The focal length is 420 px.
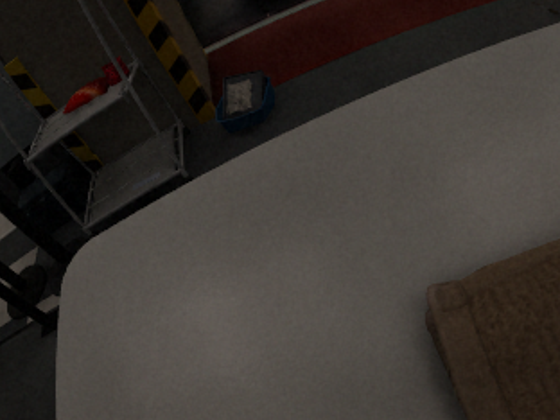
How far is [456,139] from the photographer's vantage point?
25.8cm

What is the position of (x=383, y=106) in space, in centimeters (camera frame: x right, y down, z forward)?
(7.6, -7.8, 30.6)

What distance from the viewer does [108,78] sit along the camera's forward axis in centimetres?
156.3

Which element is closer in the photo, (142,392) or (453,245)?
(453,245)

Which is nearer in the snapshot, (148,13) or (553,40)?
(553,40)

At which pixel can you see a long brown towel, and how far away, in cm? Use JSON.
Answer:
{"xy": [551, 386], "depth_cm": 14.0}

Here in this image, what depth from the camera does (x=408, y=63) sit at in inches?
66.84

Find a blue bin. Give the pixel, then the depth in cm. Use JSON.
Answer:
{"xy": [262, 115], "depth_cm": 178.0}

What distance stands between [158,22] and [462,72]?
5.366ft

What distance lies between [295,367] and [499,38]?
1.875m

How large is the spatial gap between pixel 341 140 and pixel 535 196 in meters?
0.141

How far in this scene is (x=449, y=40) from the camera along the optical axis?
1.709 m

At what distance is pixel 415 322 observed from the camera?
0.640ft

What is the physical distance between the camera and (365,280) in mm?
222

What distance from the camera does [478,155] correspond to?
0.795 ft

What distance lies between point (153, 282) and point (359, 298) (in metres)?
0.150

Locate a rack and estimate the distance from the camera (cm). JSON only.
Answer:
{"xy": [135, 180], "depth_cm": 179.6}

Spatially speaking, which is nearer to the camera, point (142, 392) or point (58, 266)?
point (142, 392)

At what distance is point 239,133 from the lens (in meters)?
1.835

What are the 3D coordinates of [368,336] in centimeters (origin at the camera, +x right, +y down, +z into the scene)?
(4.3, 6.3, 20.1)
